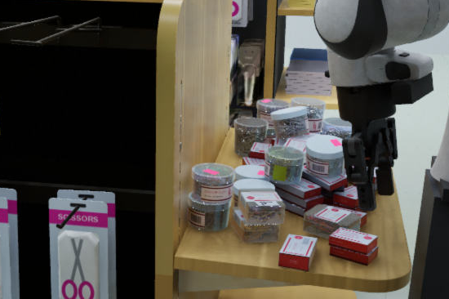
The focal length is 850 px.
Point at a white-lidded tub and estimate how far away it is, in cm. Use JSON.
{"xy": [324, 167], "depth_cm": 124.9}
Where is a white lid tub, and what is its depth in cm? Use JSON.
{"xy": [295, 124], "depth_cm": 139.0}
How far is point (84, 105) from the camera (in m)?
1.367
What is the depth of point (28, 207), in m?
1.432
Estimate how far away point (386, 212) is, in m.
1.270
